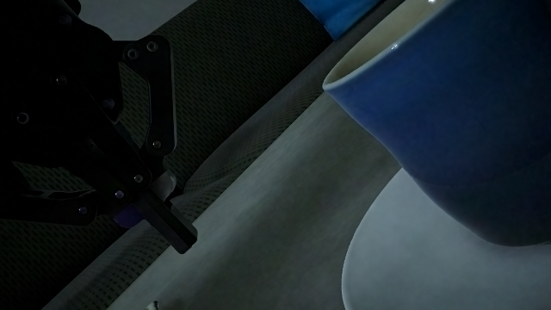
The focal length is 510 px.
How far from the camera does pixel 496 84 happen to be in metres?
0.116

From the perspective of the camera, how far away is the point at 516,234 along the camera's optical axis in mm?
133

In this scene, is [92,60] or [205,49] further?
[205,49]

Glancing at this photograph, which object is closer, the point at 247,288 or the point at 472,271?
the point at 472,271

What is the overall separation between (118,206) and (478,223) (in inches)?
7.17

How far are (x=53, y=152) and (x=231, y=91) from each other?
104.4cm

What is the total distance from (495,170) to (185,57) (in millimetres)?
1216

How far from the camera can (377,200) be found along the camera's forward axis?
21.5 cm

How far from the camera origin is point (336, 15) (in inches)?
51.46

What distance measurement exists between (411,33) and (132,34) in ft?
4.831

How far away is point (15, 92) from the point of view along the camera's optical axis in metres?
0.246

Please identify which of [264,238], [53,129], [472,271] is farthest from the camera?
[264,238]

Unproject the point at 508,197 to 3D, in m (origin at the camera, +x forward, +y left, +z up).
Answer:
(0.126, -0.057, -0.010)

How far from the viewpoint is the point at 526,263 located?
13.5cm

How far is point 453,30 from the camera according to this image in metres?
0.112

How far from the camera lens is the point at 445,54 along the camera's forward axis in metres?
0.114

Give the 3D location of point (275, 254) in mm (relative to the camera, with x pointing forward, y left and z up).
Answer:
(303, 0, -59)

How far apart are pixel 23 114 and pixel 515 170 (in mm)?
213

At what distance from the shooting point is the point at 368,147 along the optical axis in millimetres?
340

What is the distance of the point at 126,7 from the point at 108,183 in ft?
4.445

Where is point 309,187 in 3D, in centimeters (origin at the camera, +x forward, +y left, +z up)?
(36.5, -2.4, -2.3)

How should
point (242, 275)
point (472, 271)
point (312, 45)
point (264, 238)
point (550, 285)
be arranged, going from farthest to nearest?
1. point (312, 45)
2. point (264, 238)
3. point (242, 275)
4. point (472, 271)
5. point (550, 285)

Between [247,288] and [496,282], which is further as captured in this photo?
[247,288]
